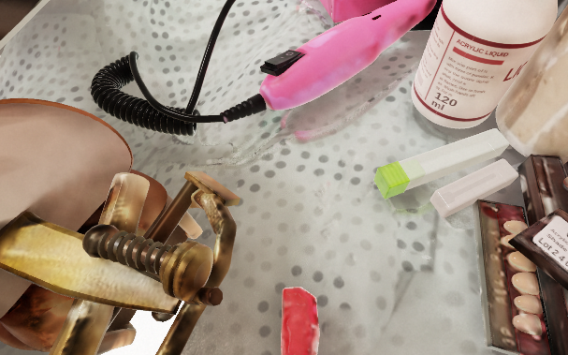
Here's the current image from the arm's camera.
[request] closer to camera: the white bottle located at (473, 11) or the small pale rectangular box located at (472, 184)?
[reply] white bottle
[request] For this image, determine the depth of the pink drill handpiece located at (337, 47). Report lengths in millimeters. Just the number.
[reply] 170
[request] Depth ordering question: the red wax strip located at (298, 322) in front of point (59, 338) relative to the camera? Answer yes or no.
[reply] no
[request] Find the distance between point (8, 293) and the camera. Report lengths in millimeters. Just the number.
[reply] 92
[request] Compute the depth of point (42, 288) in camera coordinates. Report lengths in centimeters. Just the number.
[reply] 11.7
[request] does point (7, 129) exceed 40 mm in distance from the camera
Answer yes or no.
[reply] yes
